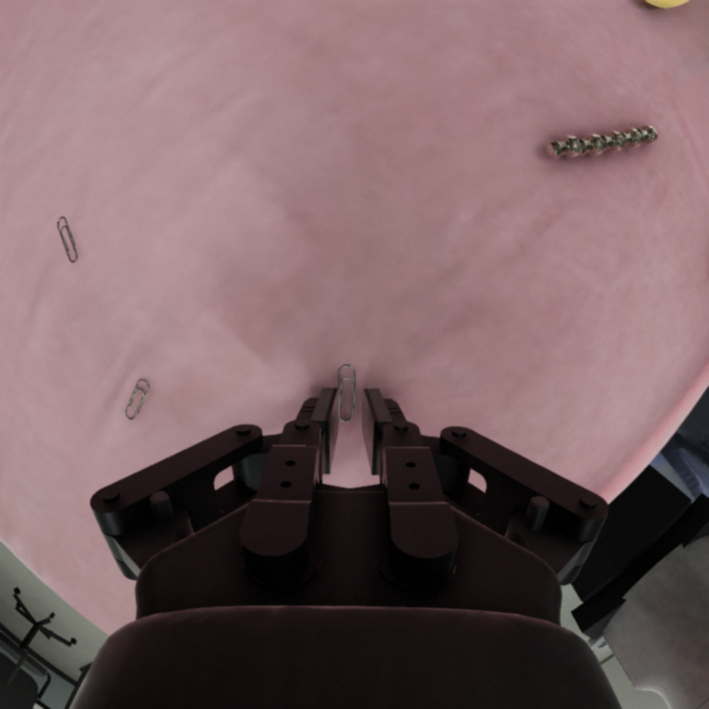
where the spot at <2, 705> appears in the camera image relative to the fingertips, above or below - below
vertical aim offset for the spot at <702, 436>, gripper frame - 10.2 cm down
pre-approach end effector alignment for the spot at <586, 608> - 21.8 cm to the right / 22.1 cm down
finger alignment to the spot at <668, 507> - 29.7 cm to the right / 13.1 cm down
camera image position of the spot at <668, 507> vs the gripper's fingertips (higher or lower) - lower
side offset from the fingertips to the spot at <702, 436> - 42.6 cm to the right
